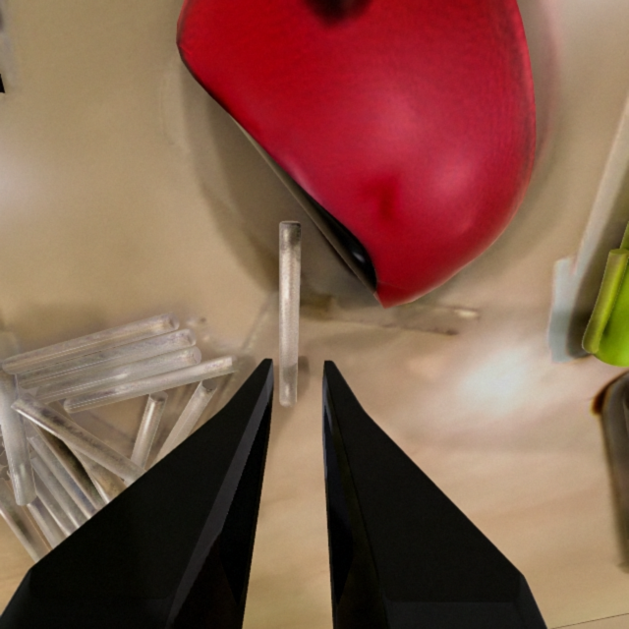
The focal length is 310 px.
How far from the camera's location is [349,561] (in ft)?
0.261

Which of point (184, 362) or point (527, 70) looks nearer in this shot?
point (527, 70)

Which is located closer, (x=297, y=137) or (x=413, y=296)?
(x=297, y=137)

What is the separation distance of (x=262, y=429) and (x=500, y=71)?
4.29 inches

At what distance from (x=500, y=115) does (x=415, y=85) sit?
24 millimetres

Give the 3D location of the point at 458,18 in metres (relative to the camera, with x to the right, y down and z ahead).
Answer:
(0.028, -0.059, 0.061)

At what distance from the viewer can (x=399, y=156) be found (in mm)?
65

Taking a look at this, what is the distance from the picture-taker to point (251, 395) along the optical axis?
0.081 m

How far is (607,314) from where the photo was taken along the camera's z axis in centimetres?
10.2

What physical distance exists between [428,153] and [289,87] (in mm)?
31

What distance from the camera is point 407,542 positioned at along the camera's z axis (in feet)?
0.141

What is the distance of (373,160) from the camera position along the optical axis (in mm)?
64

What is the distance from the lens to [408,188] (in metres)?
0.067

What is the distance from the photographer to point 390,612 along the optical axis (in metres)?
0.035

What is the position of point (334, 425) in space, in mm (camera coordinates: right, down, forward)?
(5, 27, 75)

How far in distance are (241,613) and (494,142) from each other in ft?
0.420

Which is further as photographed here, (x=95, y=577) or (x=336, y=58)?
(x=336, y=58)
